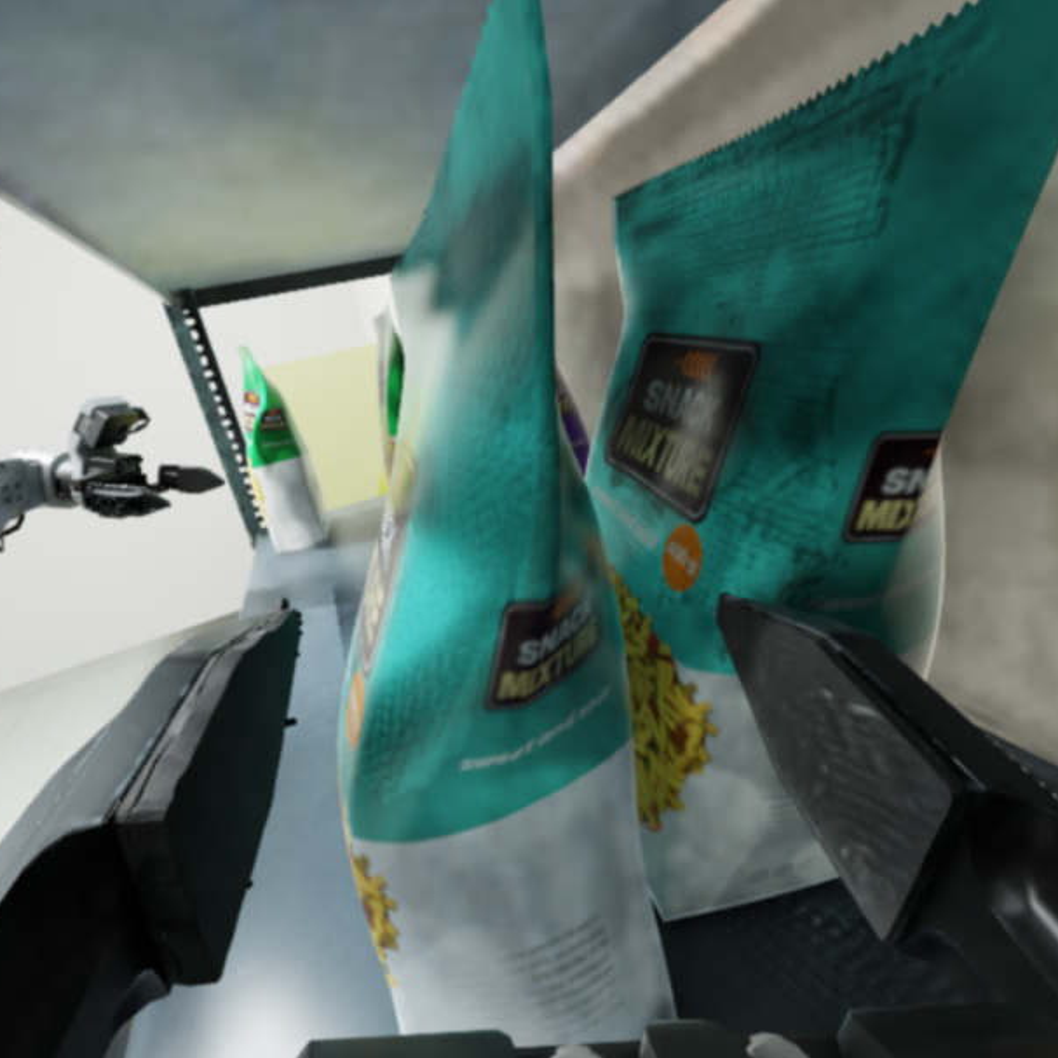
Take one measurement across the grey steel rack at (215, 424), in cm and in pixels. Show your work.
Real span: about 37.7 cm
Edges: (175, 291), (260, 533)
Span in pixels = sqrt((260 - 175)^2 + (533 - 291)^2) = 256 px
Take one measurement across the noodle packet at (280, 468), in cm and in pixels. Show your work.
Real span: about 28.5 cm
Edges: (239, 345), (307, 548)
Span in pixels = sqrt((307 - 239)^2 + (548 - 345)^2) = 214 px
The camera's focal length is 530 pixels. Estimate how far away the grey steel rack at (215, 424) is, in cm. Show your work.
Distance from the camera = focal length * real span / span in pixels = 530 * 37.7 / 256 = 78.1 cm
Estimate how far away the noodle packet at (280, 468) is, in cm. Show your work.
Distance from the camera = focal length * real span / span in pixels = 530 * 28.5 / 214 = 70.6 cm
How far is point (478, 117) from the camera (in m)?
0.082
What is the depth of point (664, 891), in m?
0.196
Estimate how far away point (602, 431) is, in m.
0.239
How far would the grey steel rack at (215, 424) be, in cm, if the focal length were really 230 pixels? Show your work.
Distance from the camera = focal length * real span / span in pixels = 230 * 37.7 / 256 = 33.9 cm
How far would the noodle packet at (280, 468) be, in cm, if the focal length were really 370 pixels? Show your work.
Distance from the camera = focal length * real span / span in pixels = 370 * 28.5 / 214 = 49.3 cm
